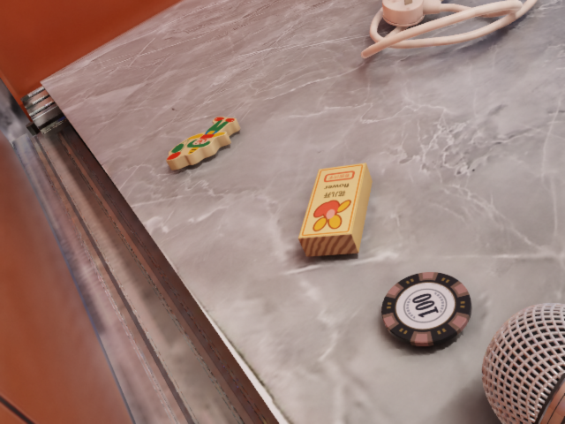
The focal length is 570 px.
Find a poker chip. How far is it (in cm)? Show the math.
Location: (415, 308)
Endpoints: (381, 309), (472, 309)
Size in the image = 472 − 381 = 91 px
Real size ≈ 4.0 cm
Depth = focal length × real size ÷ size in the image = 570 × 4.0 ÷ 91 = 25.1 cm
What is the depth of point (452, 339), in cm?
24.7
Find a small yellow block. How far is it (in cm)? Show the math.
Location: (333, 187)
Endpoints: (308, 204), (366, 215)
Size in the image = √((366 − 308)² + (215 − 204)²) = 59 px
Real size ≈ 3.2 cm
Depth = focal length × real size ÷ size in the image = 570 × 3.2 ÷ 59 = 30.9 cm
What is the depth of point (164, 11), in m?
0.758
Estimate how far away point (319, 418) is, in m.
0.244
